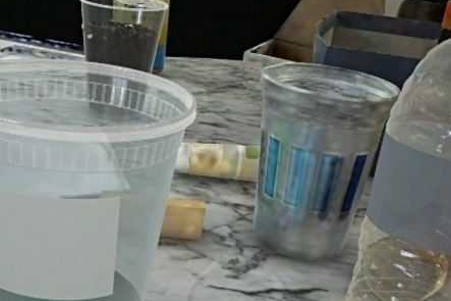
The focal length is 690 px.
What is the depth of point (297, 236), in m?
0.478
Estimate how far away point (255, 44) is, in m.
1.386
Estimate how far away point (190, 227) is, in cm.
49.4
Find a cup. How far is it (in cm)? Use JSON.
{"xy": [323, 144], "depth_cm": 44.7}
